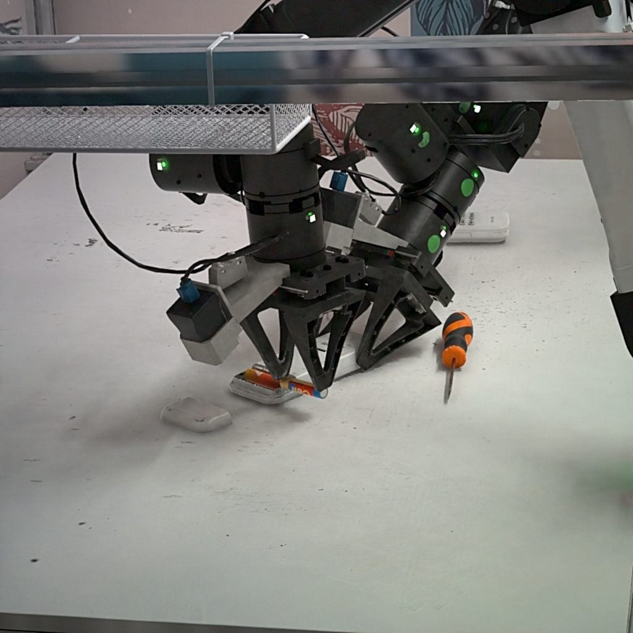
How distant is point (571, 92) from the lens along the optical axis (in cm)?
109.4

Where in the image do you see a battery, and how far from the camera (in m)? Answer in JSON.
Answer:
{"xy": [301, 387], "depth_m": 1.637}

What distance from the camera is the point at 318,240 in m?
1.588

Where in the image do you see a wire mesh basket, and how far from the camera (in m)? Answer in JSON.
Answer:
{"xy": [244, 117], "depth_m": 1.252}

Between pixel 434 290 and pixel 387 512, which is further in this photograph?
pixel 434 290

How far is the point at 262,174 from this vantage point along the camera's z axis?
1561 mm

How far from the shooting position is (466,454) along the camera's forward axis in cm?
155.5

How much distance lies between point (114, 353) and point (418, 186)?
11.51 inches

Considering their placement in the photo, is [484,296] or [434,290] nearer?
[434,290]

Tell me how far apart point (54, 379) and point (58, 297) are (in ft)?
0.691

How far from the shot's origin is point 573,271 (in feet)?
6.381

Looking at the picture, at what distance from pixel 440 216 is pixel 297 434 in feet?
0.849

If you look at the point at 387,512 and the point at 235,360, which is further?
the point at 235,360

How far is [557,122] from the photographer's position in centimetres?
237.5

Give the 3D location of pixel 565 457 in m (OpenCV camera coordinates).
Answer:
(0.182, 0.103, 1.543)

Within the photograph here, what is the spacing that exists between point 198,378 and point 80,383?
0.316 feet

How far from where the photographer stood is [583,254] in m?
1.991

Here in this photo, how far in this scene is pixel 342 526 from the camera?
1444mm

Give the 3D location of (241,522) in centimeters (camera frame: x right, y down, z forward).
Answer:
(-5.2, 14.2, 145.8)
